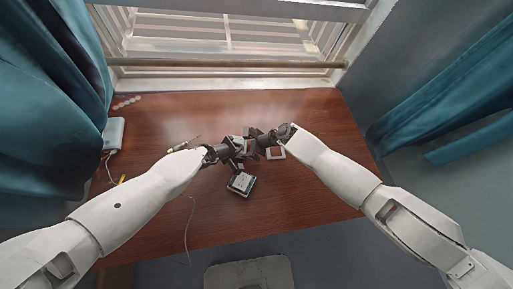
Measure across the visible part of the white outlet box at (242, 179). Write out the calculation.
Real size ≈ 8.6 cm
Edges: (236, 192), (246, 172)
Apparent size = √((246 - 236)² + (192 - 172)²) = 22 px
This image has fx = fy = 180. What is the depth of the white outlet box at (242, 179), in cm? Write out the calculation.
Depth = focal length · real size / apparent size = 180 · 8.6 / 22 = 70.4 cm
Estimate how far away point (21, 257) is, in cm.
23.0
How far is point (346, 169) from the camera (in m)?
0.468
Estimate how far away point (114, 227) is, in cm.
31.5
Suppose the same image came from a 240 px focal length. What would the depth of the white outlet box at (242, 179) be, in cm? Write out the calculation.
Depth = focal length · real size / apparent size = 240 · 8.6 / 22 = 93.8 cm
